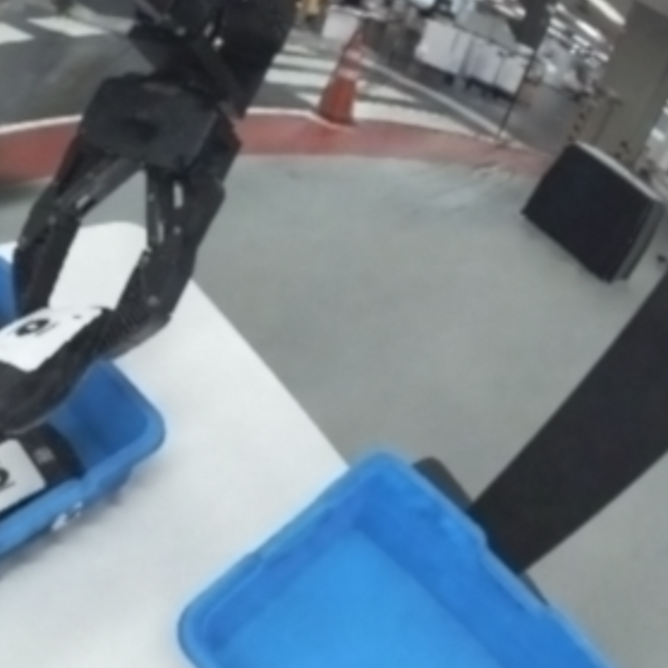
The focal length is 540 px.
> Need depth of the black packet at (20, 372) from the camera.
Roughly 239 mm.
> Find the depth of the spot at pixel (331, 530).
I'd say 407 mm.
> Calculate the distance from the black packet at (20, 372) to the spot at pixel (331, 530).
Estimated: 270 mm.
